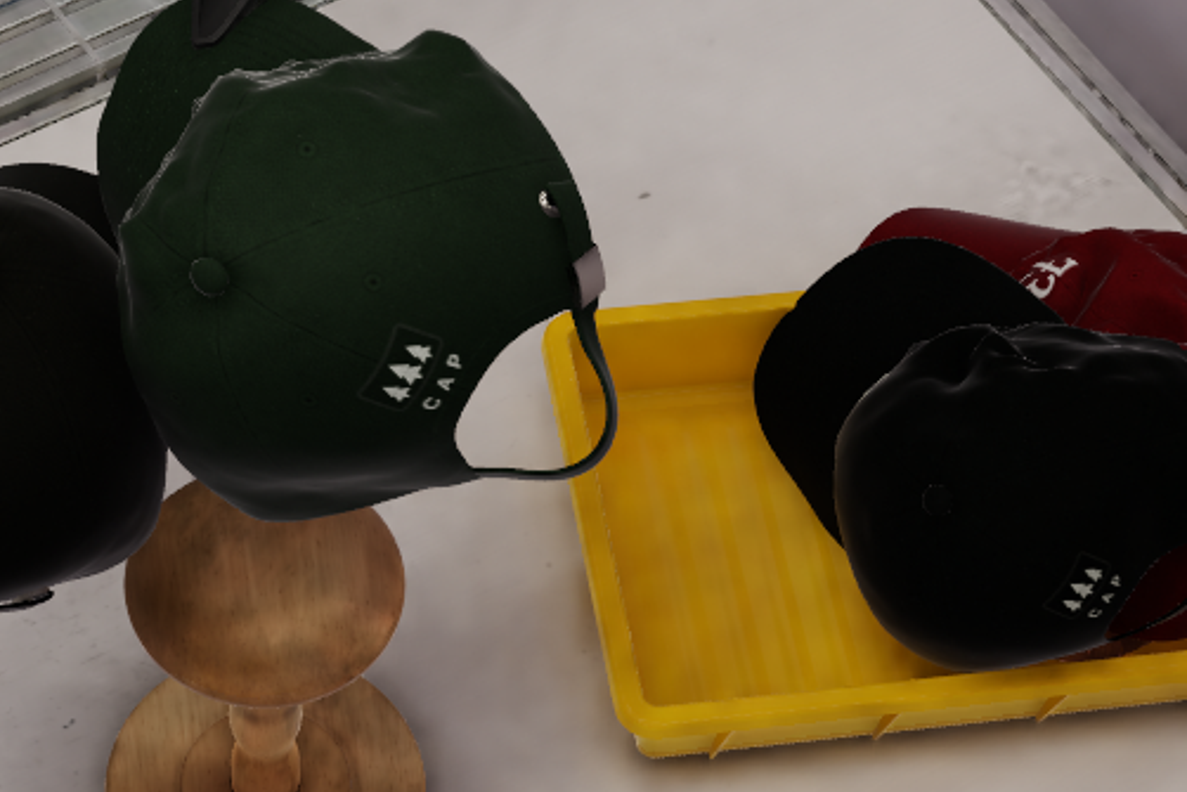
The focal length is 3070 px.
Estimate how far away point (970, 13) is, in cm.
179.4
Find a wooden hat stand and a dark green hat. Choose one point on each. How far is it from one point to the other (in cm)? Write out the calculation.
Wooden hat stand: pixel (240, 769), depth: about 146.1 cm
Dark green hat: pixel (322, 154), depth: about 110.9 cm
Difference across the image: about 24.2 cm
Depth difference = 146.1 - 110.9 = 35.2 cm
Straight-line distance = sqrt(difference across the image^2 + depth difference^2) = sqrt(24.2^2 + 35.2^2) = 42.7 cm
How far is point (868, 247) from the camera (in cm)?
159.5
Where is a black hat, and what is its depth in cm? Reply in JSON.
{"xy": [906, 429], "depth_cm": 145.5}
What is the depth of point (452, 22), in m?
1.772
